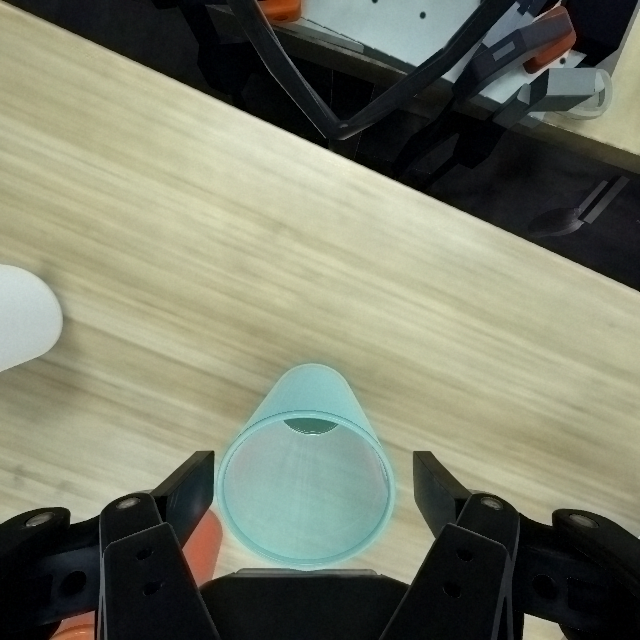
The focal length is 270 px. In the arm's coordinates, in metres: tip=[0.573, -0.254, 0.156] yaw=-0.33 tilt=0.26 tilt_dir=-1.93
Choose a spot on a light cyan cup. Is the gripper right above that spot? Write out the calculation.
Light cyan cup: at (328, 479)
Going straight down, the gripper lands at: (316, 399)
Error right in the picture: about 0.008 m
Error up in the picture: about -0.031 m
Picture right, in the arm's axes = (cos(yaw), sin(yaw)) = (cos(-0.33), sin(-0.33)) = (0.946, -0.324)
Picture up, in the arm's axes = (-sin(yaw), cos(yaw)) = (0.324, 0.946)
Move = error right * picture right + error up * picture up = 0.008 * (0.946, -0.324) + (-0.031) * (0.324, 0.946) = (-0.002, -0.032) m
Goal = tip + move = (0.573, -0.254) + (-0.002, -0.032) = (0.571, -0.286) m
Length of the move = sqrt((-0.002)^2 + (-0.032)^2) = 0.032 m
Lined up (within 0.02 m)? 0.032 >= 0.02, so no
